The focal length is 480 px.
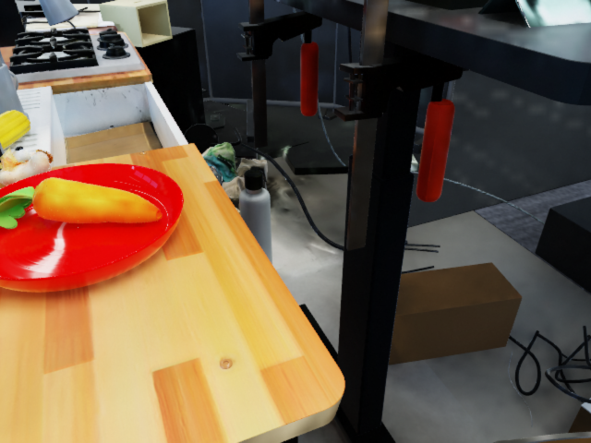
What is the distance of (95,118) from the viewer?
0.829 m

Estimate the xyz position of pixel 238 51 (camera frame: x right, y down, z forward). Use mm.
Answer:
(-245, -736, 2084)

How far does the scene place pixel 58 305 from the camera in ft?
1.107

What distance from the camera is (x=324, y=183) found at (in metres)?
1.665

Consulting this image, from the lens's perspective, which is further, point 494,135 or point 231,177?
point 494,135

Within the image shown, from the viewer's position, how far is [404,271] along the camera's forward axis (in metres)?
1.256

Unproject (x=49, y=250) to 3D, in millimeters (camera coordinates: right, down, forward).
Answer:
(-199, 24, 388)

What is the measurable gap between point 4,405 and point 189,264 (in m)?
0.153

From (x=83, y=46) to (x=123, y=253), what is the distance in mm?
648

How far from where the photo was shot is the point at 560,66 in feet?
0.802

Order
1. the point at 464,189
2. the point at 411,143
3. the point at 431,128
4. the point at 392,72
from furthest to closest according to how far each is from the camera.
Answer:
the point at 464,189 → the point at 411,143 → the point at 431,128 → the point at 392,72

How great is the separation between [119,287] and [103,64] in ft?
2.005

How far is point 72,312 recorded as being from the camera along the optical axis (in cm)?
33.2

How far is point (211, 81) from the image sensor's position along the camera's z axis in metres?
2.179

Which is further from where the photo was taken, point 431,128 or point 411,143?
point 411,143

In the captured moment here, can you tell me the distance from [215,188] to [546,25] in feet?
1.012

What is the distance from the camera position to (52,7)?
56.9 centimetres
